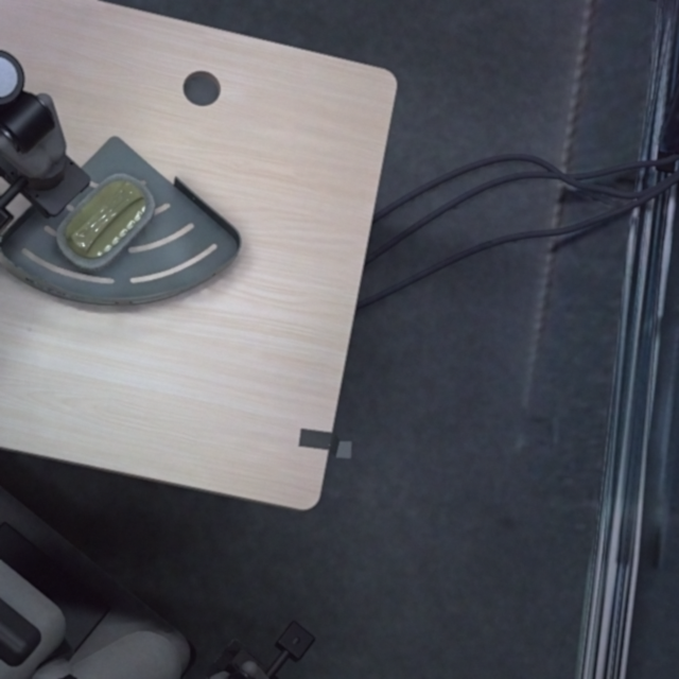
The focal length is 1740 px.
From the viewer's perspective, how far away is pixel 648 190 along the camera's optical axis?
294.2cm

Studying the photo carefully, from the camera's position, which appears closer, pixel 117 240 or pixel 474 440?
pixel 117 240

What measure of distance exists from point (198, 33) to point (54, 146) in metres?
0.371

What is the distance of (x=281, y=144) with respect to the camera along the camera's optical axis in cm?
225.7

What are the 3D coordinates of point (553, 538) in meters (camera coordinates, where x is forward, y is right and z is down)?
(2.852, 0.350, 0.326)

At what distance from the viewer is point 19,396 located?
2.125 metres

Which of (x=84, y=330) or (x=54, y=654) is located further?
(x=84, y=330)

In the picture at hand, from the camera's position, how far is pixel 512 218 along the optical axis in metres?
2.973

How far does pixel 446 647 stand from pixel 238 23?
3.620ft

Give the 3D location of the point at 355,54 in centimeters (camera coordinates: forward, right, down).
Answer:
(299.6, 2.8, -49.0)

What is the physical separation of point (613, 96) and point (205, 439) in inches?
48.99

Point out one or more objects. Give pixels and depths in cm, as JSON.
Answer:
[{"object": "olive green sponge", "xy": [101, 244], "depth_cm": 215.3}]

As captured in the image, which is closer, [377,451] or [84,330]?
[84,330]

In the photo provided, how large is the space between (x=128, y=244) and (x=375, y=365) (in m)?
0.776

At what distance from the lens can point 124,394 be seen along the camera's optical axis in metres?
2.147

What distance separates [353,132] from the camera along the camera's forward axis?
227.8 centimetres

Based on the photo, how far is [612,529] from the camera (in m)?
2.814

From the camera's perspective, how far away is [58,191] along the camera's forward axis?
6.711 feet
